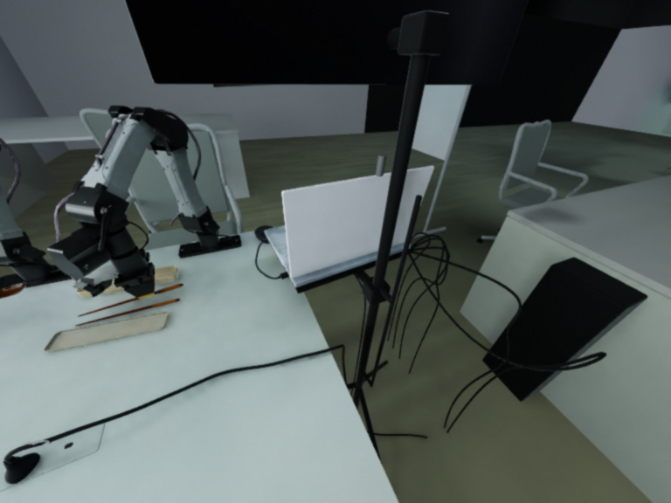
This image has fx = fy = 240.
depth from camera for the cutlery case lid at [68, 337]
I need it in mm. Answer in JSON.

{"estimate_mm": 564}

Work out how far the black power cable at [29, 444] is from the camera's viewpoint. I need it in mm. Answer in JSON.

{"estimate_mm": 358}

Compute the depth of the surface at [312, 396] in camera coordinates. I need it in mm. Answer in JSON.

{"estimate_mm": 481}

The surface at [258, 406] is how far from the camera in mm? Answer in JSON.

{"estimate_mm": 464}

Tell me the distance from the viewpoint to the surface at [307, 357]. I need it in mm. Answer in JSON.

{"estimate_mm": 545}

Straight-line distance, the black power cable at [29, 444] to the surface at [89, 451] in mm? Answer in JSON.

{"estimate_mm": 77}

